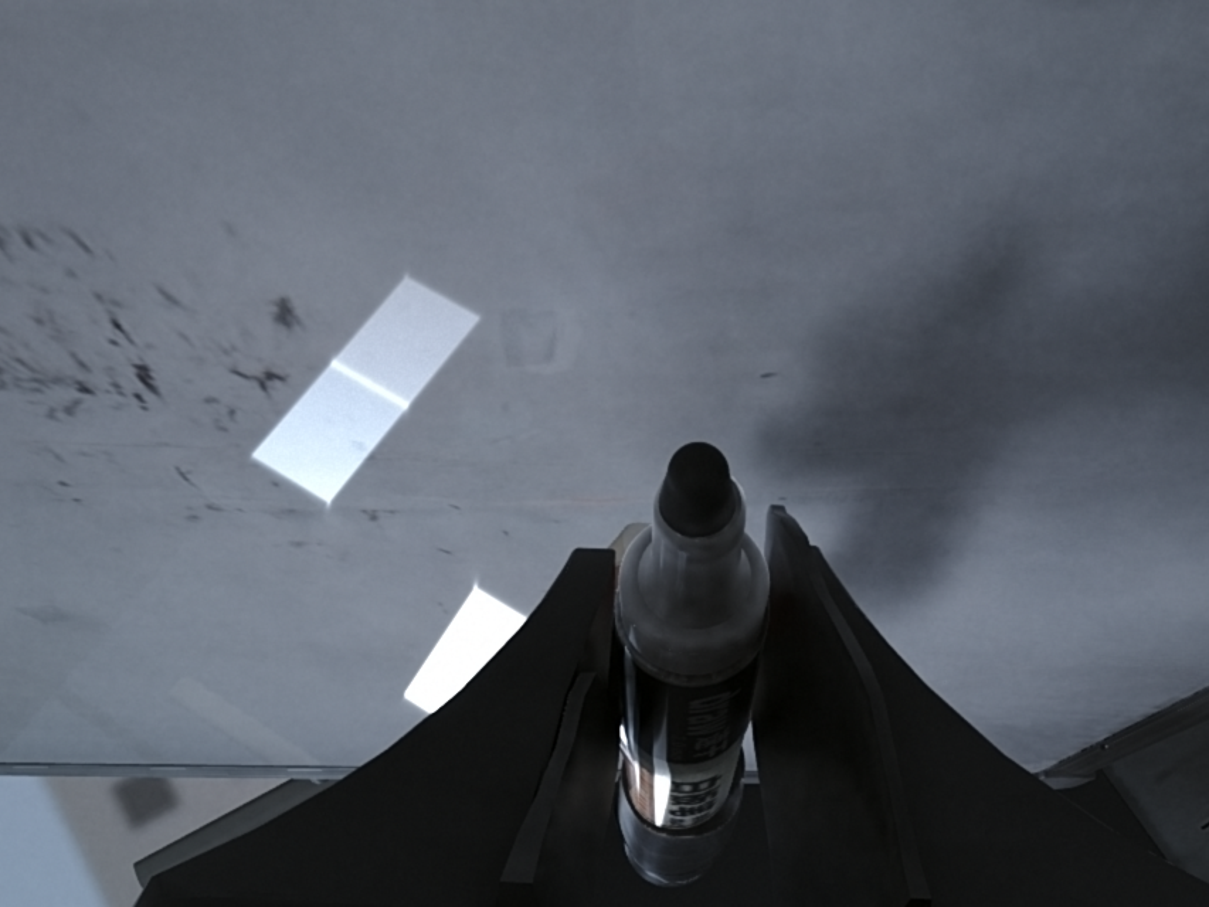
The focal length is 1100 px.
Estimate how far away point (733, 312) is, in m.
0.139
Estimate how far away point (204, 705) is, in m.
0.342
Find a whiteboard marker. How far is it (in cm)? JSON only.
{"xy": [706, 553], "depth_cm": 8.3}
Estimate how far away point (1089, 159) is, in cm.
11.3
